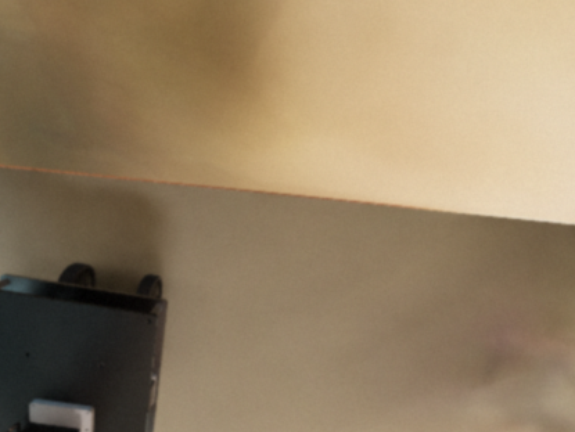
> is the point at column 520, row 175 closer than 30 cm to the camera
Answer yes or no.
No.
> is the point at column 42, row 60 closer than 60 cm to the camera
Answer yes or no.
Yes.
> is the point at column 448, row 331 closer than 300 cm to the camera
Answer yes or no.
Yes.
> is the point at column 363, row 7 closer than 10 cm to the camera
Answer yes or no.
No.
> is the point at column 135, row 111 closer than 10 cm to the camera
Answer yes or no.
No.
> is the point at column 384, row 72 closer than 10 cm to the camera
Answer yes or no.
No.
